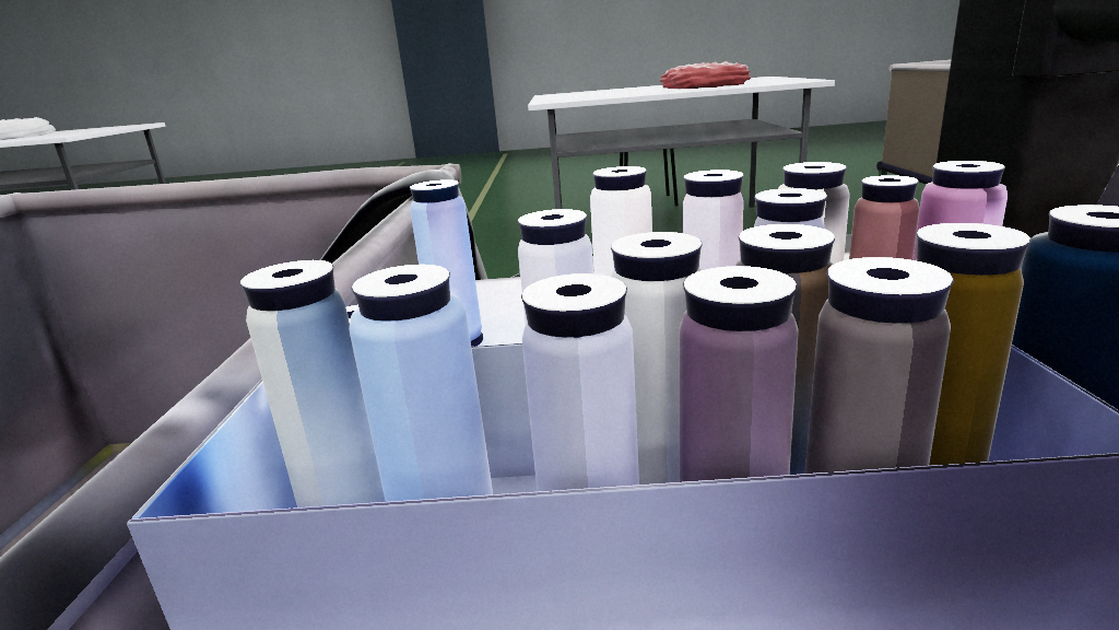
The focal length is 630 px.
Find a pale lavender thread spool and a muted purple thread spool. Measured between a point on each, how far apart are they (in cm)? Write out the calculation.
Pale lavender thread spool: at (592, 411), depth ≈ 16.7 cm
Muted purple thread spool: at (733, 427), depth ≈ 16.4 cm
Offset across the image ≈ 3.7 cm
Depth offset = 16.7 − 16.4 = 0.3 cm
Total distance = √(offset across the image² + depth offset²) = √(3.7² + 0.3²) = 3.7 cm
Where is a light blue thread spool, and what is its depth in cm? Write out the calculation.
Location: (433, 413)
Edges: (362, 392), (475, 376)
Apparent size = √((475 − 362)² + (392 − 376)²) = 114 px
Actual size ≈ 3.4 cm
Depth = focal length × actual size / apparent size = 630 × 3.4 / 114 = 18.8 cm
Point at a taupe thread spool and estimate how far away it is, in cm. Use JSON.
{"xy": [857, 341], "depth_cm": 15.6}
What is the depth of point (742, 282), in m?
0.170
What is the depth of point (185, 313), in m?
0.884
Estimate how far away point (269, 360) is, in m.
0.202
